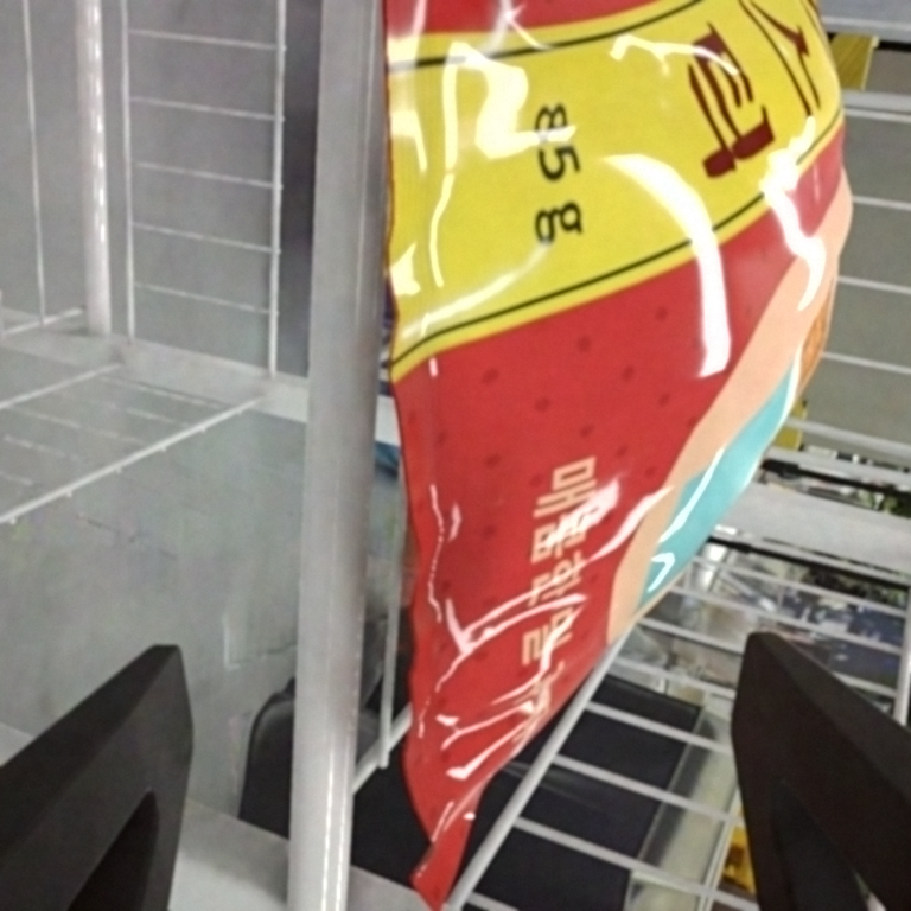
the white wire rack at column 243, row 873 above/below tool axis (wrist cam) ... 0.091 m down
tool tip to the red snack bag at column 587, row 343 ... 0.046 m
distance from fingertips to the spot at pixel column 503, row 309 ... 0.043 m
gripper nearer the spot at pixel column 740, row 650 vs the spot at pixel column 128, row 364 ... the spot at pixel column 740, row 650
